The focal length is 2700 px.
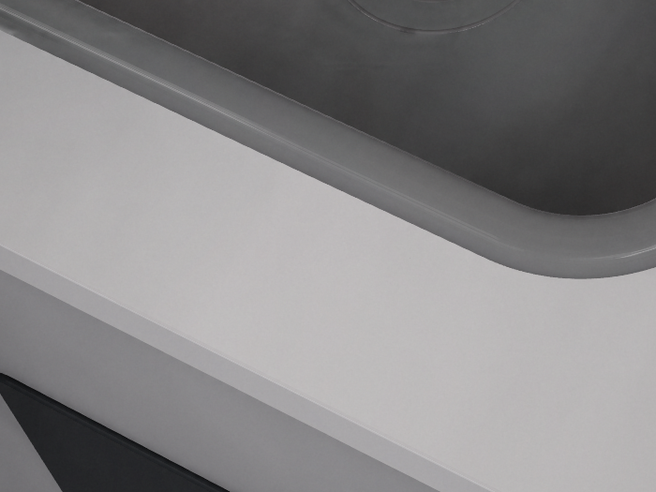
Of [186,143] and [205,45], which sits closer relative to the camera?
[186,143]

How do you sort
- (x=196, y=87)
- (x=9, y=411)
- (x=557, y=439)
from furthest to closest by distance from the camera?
(x=9, y=411), (x=196, y=87), (x=557, y=439)

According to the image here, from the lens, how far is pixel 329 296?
56.5cm

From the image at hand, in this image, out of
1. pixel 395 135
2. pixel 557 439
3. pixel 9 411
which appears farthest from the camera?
pixel 9 411

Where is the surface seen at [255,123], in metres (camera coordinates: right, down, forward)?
(-0.016, -0.026, 0.579)

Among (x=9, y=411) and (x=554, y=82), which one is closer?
(x=554, y=82)

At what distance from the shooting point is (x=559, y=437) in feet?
1.787

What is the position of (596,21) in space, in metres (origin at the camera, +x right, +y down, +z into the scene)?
(0.065, -0.055, 0.658)

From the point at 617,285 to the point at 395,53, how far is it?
0.125 m

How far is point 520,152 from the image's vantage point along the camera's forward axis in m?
0.645

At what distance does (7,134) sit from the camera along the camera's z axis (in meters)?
0.592

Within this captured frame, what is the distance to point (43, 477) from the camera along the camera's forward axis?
2.633 ft

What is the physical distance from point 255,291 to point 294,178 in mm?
27

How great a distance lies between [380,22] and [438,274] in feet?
0.389

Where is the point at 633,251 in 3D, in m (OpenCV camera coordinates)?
(0.063, 0.001, 0.555)

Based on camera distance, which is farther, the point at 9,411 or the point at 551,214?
the point at 9,411

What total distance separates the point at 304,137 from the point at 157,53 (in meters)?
0.040

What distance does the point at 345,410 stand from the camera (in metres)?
0.553

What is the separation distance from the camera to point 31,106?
59.5cm

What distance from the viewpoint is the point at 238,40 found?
2.195 feet

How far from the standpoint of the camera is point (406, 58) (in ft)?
2.167

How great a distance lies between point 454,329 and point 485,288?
0.037 feet

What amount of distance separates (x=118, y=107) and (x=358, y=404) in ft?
0.295
